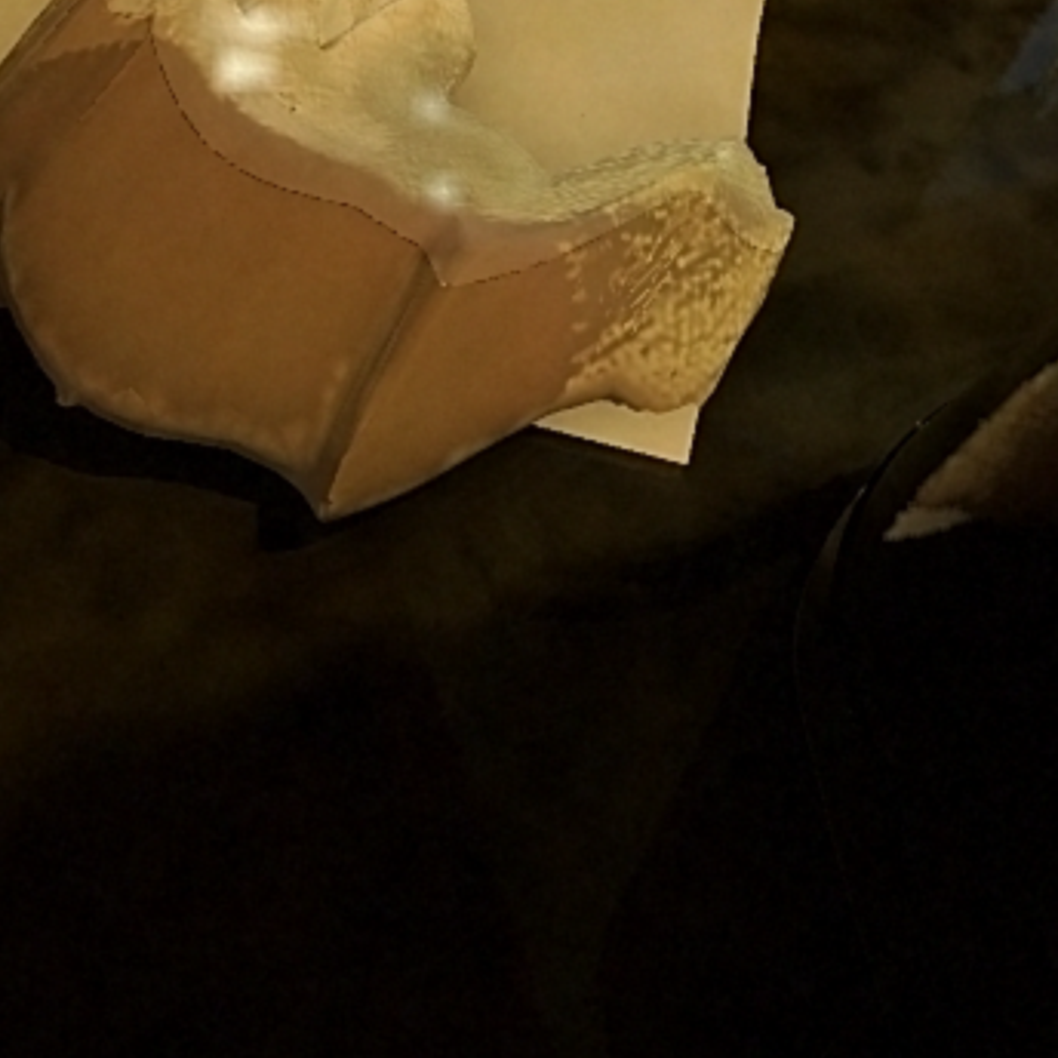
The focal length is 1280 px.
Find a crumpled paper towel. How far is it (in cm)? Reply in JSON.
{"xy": [66, 158], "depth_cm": 15.3}
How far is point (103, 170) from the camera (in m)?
0.152
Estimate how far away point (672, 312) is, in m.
0.169
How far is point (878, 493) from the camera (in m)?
0.142
